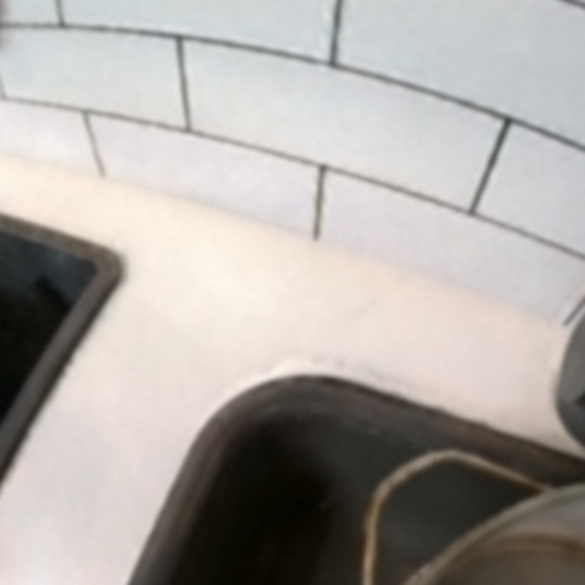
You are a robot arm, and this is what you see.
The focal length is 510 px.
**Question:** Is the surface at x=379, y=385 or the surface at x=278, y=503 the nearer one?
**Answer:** The surface at x=379, y=385

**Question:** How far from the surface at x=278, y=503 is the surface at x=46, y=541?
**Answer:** 0.088 m

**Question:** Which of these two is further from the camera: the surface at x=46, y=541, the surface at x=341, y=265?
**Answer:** The surface at x=341, y=265

